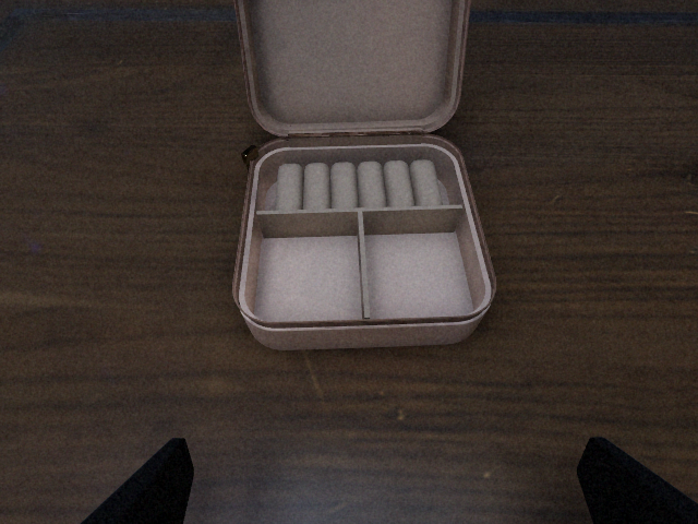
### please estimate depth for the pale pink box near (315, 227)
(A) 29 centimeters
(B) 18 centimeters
B

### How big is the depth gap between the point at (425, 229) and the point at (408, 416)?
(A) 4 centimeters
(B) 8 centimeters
A

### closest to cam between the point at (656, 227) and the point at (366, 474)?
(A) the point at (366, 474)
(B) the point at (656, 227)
A

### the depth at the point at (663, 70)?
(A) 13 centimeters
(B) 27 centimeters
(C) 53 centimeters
B

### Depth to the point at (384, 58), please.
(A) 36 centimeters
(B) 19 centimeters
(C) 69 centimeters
B

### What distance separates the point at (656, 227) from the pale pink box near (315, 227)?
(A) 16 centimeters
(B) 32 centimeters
A

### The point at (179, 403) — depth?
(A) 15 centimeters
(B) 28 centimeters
A

